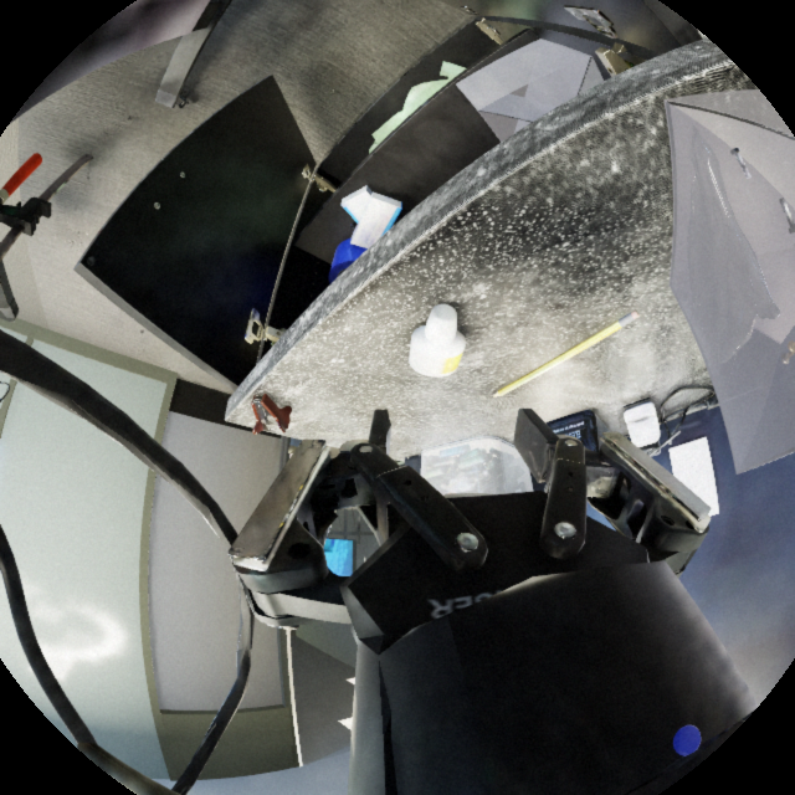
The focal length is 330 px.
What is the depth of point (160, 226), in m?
0.280
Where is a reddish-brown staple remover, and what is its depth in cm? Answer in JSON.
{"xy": [282, 417], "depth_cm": 37.6}
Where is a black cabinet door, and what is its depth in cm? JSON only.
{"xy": [181, 260], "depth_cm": 32.2}
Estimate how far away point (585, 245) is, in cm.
16.5
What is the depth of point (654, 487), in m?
0.085
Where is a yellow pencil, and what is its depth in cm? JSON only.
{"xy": [615, 328], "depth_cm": 23.1}
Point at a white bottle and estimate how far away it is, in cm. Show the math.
Position in the image: (439, 360)
Edge pixels: (410, 348), (462, 356)
Size in pixels = √((462 - 410)² + (356 - 348)²) = 53 px
Actual size ≈ 4.1 cm
Distance = focal length × actual size / size in pixels = 330 × 4.1 / 53 = 25.5 cm
